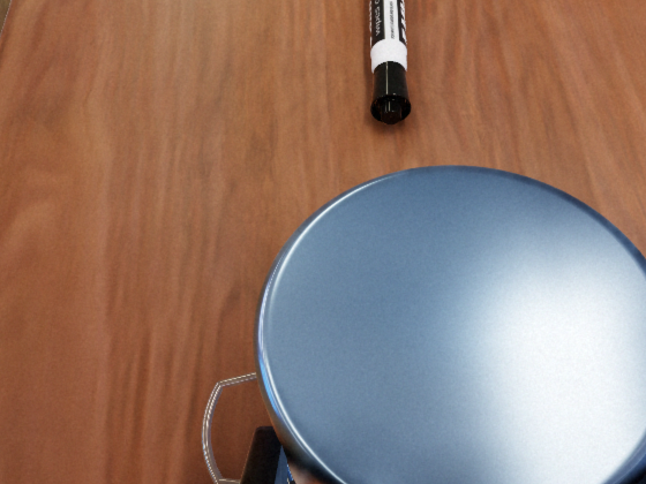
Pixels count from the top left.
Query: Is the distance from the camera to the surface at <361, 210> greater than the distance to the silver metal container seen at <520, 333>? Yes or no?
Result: yes
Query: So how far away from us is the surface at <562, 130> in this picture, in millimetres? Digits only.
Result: 299
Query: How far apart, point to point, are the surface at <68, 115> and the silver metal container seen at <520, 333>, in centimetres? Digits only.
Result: 26
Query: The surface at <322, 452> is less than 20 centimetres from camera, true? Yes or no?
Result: yes
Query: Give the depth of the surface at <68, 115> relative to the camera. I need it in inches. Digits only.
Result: 12
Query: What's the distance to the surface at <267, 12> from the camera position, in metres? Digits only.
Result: 0.35
